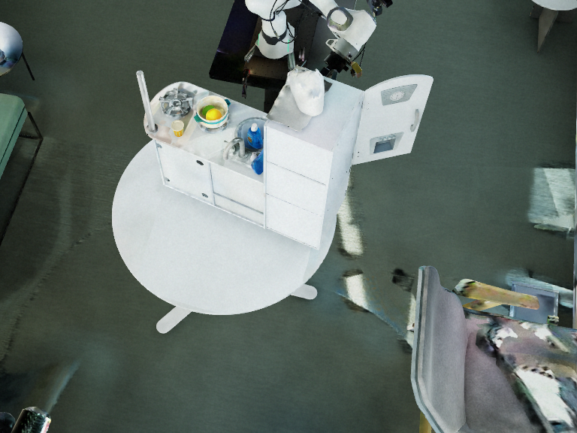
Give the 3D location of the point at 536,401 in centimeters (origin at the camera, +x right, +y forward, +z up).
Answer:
(106.8, 328.9, -79.7)

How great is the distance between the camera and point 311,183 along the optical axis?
2.77 metres

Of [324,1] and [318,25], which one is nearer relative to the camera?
[324,1]

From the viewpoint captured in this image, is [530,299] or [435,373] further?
[530,299]

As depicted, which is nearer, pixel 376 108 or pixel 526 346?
pixel 376 108

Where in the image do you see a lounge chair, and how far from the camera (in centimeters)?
[478,392], 334.2 centimeters

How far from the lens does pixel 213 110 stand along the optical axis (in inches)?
116.08

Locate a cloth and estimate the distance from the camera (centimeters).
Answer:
[308, 95], 256.2 centimeters

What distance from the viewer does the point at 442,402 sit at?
3.06 meters

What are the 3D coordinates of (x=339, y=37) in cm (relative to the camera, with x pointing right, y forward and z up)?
(19.1, 282.2, 66.8)

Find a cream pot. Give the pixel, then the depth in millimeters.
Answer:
[225, 103], 2982 millimeters

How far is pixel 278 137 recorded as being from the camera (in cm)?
260.6

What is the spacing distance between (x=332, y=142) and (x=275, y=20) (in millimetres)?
1095

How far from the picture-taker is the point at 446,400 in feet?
10.18

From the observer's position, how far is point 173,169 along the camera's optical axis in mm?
3173

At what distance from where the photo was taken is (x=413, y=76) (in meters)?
2.63

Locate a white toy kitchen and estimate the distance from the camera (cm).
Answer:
(316, 178), 272.1 cm

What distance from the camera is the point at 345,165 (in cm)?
295.1

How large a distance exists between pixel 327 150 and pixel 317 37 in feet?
4.49

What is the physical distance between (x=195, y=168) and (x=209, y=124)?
21.9 cm

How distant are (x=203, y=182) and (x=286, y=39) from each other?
0.88 metres
